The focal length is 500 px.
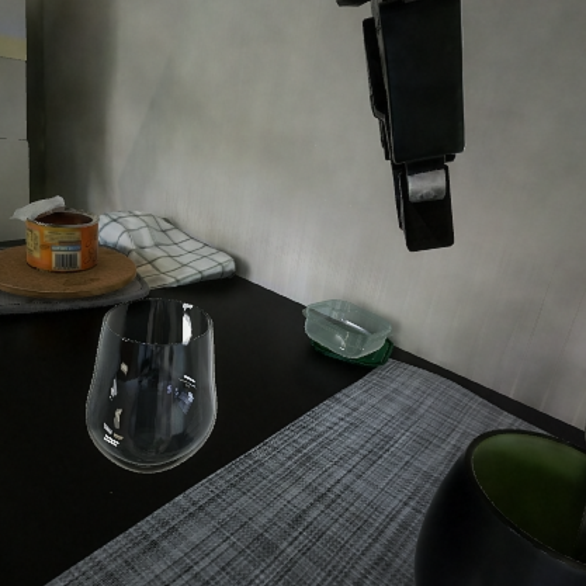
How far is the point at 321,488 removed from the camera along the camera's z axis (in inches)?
14.29

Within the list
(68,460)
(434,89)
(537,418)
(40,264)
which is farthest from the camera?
(40,264)

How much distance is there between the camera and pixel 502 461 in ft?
0.923

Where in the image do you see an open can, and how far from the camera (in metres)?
(69,232), 0.584 metres

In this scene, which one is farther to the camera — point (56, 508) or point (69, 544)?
point (56, 508)

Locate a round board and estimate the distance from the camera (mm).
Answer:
(3, 274), 569 mm

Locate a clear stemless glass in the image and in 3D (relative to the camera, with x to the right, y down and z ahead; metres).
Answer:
[165, 423], at (-0.081, 0.082, 0.314)

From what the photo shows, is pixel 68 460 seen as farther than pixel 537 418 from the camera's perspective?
No

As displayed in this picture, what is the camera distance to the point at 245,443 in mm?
397

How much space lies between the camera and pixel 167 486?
34.2 cm

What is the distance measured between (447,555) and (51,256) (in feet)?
1.750

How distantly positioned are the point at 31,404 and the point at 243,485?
188mm

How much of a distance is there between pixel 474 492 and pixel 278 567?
136 millimetres

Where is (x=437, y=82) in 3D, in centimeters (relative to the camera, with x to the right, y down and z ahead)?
(5.2, -7.6, 17.6)

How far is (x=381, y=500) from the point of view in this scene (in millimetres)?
362

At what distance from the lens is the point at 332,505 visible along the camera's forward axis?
0.350 m

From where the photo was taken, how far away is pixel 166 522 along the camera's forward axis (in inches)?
12.35

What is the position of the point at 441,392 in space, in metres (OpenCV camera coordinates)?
(0.149, 0.100, 0.505)

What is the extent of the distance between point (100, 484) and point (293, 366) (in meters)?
0.234

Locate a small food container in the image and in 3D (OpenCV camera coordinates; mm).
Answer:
(328,329), at (37, 39, 532)

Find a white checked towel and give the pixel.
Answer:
[196, 263]

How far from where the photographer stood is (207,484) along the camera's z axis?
0.349 meters
